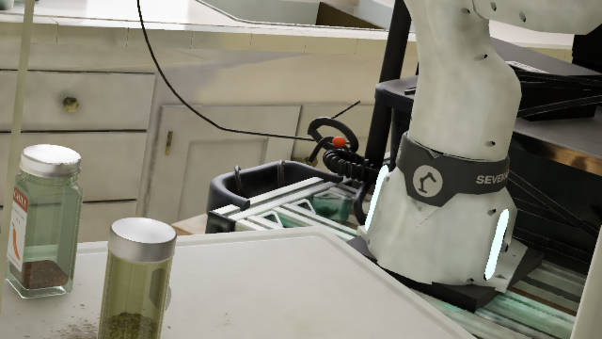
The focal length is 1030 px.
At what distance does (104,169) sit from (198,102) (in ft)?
0.844

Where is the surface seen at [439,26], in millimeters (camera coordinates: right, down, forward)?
(142, -146, 1058)

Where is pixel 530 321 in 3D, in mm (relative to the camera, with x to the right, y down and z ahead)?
(244, 162, 1104)

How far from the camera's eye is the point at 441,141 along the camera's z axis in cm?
107.5

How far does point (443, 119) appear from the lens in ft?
3.506

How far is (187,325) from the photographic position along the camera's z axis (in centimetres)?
76.4

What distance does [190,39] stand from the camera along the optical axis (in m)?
2.197

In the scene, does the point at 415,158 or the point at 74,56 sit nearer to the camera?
the point at 415,158

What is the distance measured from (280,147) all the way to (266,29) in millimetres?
292

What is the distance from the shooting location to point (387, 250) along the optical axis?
3.679 ft

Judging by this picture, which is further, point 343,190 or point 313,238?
point 343,190

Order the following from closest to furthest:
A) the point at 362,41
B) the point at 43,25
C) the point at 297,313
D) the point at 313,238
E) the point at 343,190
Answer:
the point at 297,313
the point at 313,238
the point at 343,190
the point at 43,25
the point at 362,41

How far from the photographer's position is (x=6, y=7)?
6.600 feet

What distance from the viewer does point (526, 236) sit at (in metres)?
1.254

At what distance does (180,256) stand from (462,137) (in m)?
0.346

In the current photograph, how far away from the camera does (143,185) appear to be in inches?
90.35

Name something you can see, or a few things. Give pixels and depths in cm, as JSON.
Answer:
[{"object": "drawer", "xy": [63, 107], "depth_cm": 210.3}, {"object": "thyme jar", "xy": [149, 275], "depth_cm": 67.3}]

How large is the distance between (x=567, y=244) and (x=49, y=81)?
1.187 m
